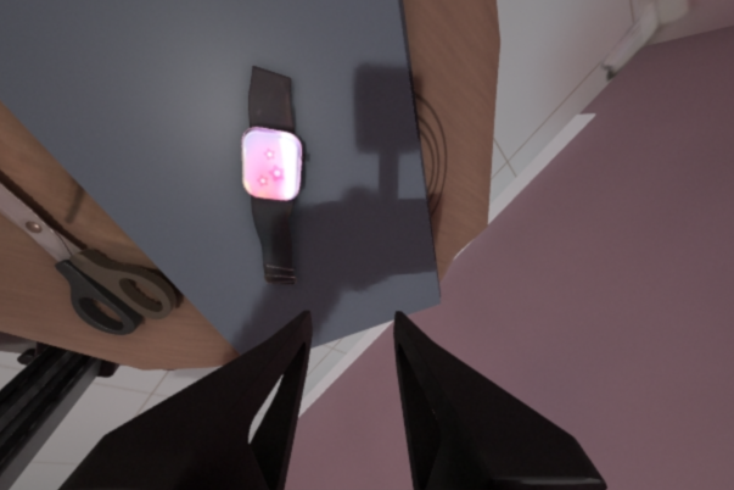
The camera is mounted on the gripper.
how far left right up down to get on pixel column 315, row 35
Round it.

1 inch to the left, 5 inches up

How far are the tips of the gripper jaws from the large scissors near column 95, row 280? Round it.

9 inches

Estimate the sideways and vertical offset of the smartwatch from the gripper's line of sight. Round it.

2 inches to the left, 2 inches up

How far is pixel column 118, row 53 laterally from where the fingertips are? Round it.

5 inches to the left

How far apart sideways are the gripper tips and pixel column 16, row 223, and in what direction? Round it.

10 inches to the left

Moving forward 5 inches along where it's aimed, does the hand stay short of the smartwatch?

No

Seen from my wrist camera, is pixel column 16, row 223 above or below my line, and how far? Round it.

1 inch up

How far ahead, along the approach direction, is pixel column 16, row 223 from the gripper fingers? Round it.

3 inches

